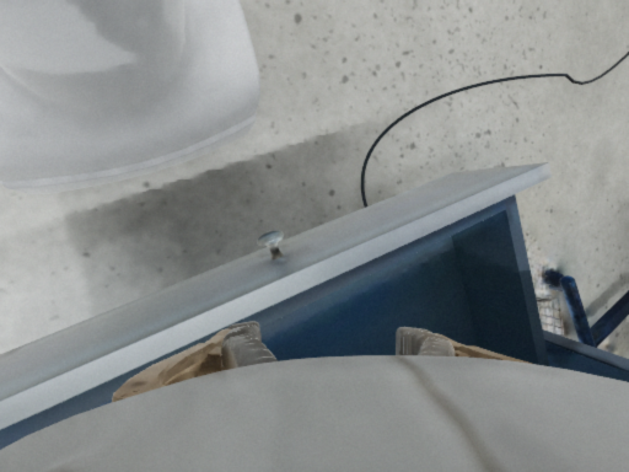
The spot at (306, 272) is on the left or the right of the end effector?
left
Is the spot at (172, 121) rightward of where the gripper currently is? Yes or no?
no
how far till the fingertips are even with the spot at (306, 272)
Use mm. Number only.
140
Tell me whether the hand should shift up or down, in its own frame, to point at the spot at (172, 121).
up
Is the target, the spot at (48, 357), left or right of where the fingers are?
left
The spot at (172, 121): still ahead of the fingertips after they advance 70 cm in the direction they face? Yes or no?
no
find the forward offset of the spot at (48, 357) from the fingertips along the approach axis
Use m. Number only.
0.128
